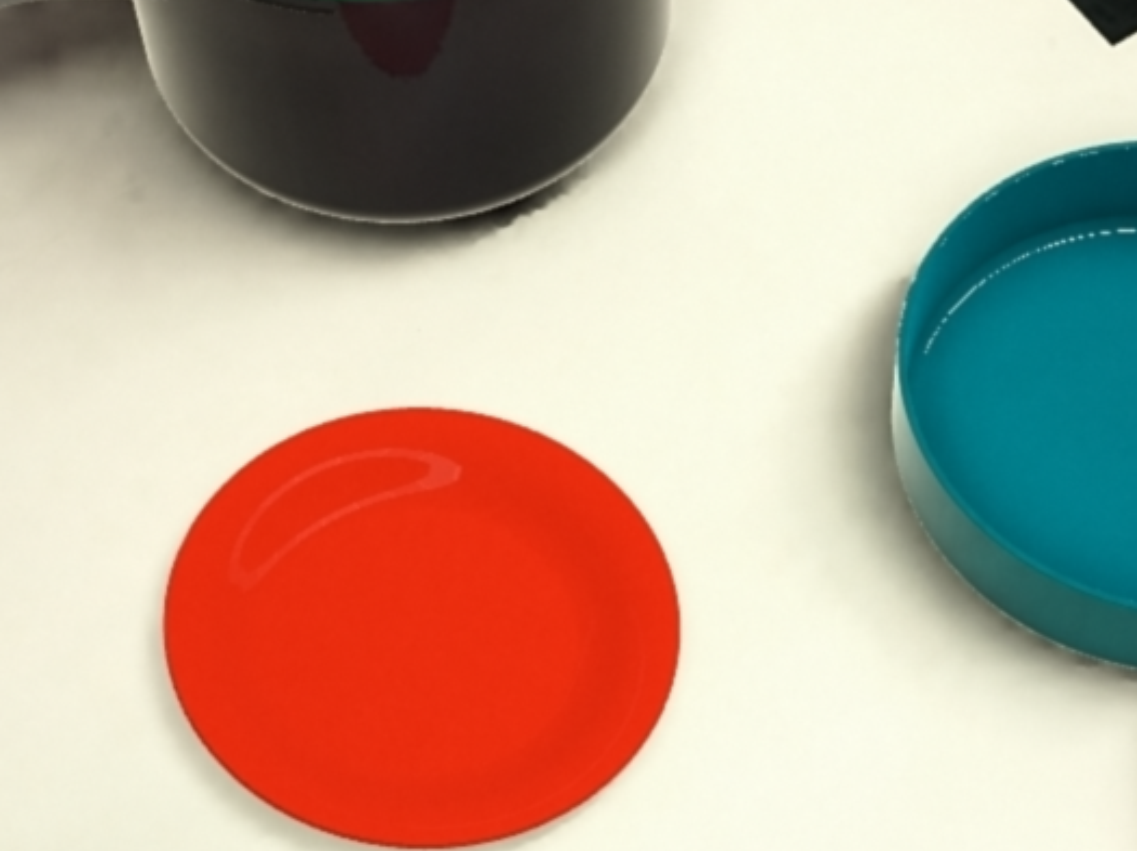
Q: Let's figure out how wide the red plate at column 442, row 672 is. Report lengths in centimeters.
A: That'd be about 9.8 centimetres.
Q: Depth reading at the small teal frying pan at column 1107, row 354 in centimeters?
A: The small teal frying pan at column 1107, row 354 sits about 100.0 centimetres away.
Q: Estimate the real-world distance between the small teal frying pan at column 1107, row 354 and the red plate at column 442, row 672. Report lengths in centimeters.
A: 15.4 centimetres or so.
